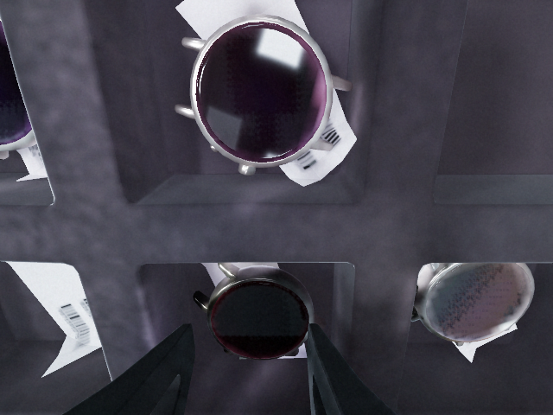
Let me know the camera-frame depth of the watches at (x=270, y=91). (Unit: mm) About 79 mm.
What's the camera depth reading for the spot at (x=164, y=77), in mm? About 90 mm.
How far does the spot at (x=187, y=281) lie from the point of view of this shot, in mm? About 116 mm.
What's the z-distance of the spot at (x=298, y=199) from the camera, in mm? About 77 mm.
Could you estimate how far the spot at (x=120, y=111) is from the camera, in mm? About 72 mm.
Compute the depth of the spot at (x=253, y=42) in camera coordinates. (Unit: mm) About 75 mm.
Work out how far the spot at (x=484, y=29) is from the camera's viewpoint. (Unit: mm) About 85 mm.
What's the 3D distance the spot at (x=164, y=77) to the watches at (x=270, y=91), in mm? About 36 mm.
